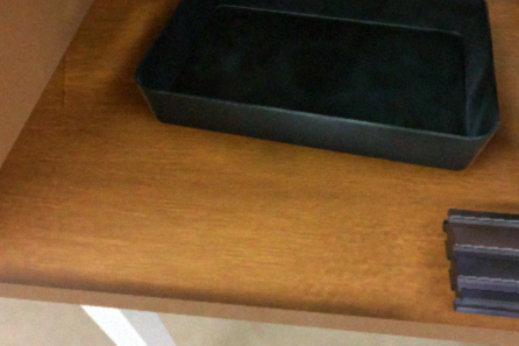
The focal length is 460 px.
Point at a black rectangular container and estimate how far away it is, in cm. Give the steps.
Position in the image: (272, 82)
Endpoints: (159, 31), (496, 85)
Apparent span = sqrt((496 - 159)^2 + (85 - 31)^2) = 341 px
Real span: about 27.5 cm
Distance = focal length * real span / apparent span = 460 * 27.5 / 341 = 37.1 cm
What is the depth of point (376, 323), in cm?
27.6
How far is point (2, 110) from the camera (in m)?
0.351
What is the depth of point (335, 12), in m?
0.457
